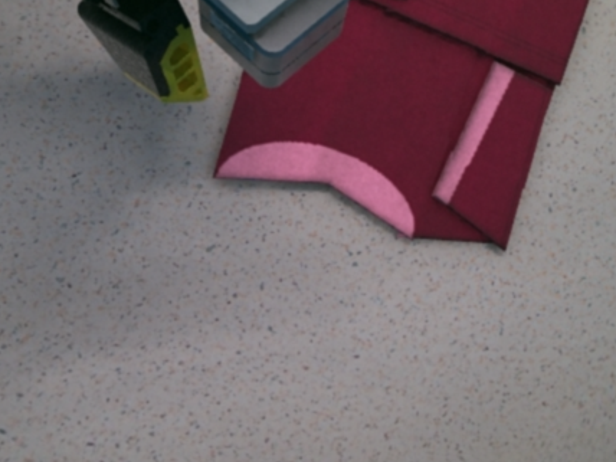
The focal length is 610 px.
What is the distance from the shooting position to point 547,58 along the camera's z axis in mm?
474

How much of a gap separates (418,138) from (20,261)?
28.8 cm

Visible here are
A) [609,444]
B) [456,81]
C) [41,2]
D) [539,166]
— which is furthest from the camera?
[609,444]

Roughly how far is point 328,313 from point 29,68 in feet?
0.873

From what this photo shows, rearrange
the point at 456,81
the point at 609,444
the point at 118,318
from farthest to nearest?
the point at 609,444, the point at 456,81, the point at 118,318

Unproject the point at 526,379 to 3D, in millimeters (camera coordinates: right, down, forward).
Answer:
(179, 122, 520)

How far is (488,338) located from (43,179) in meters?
0.358

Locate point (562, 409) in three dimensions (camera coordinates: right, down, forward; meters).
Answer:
(0.213, 0.150, 0.536)

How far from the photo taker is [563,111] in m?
0.495

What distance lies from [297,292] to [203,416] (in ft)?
0.368

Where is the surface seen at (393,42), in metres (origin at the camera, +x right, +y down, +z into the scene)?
(0.060, -0.133, 0.434)

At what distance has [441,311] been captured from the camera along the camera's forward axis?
0.487m

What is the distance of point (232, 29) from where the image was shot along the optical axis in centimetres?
20.9

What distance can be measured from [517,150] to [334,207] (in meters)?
0.149

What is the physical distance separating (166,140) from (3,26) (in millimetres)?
121

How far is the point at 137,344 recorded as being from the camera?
0.418 meters

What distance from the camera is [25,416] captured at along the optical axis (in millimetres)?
402

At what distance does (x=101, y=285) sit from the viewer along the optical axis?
40.5 cm

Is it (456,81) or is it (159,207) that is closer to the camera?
(159,207)

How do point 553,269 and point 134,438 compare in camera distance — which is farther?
point 553,269

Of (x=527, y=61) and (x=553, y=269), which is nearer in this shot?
(x=527, y=61)

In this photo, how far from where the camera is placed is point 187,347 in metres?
0.430

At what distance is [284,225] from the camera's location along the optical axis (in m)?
0.439
